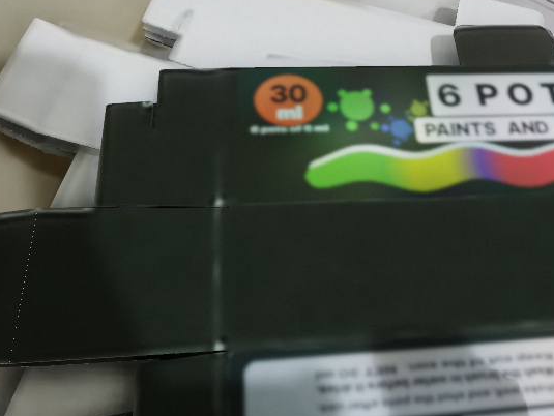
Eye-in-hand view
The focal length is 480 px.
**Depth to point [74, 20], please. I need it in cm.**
I'd estimate 17.3 centimetres.

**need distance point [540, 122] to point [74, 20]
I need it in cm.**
The distance is about 15.6 centimetres.

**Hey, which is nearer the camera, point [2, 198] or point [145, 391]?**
Point [145, 391] is nearer the lens.

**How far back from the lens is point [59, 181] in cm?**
Depth: 21.5 centimetres.

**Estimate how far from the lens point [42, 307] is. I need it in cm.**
10.3 centimetres or so.

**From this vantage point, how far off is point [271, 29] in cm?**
14.7 centimetres or so.

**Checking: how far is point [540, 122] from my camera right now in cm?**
Somewhere near 12.1 centimetres.

